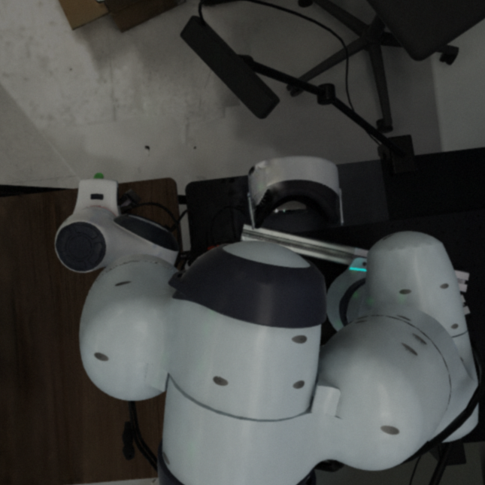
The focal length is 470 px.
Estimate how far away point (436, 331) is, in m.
0.440
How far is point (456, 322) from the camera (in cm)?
54.8
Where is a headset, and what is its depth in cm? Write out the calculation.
Location: (307, 175)
Edges: (247, 193), (340, 189)
Apparent span = sqrt((340 - 247)^2 + (193 - 189)^2) = 93 px
Actual span: about 17.3 cm
Depth = focal length * actual span / apparent span = 470 * 17.3 / 93 = 87.4 cm
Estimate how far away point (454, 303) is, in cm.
55.2
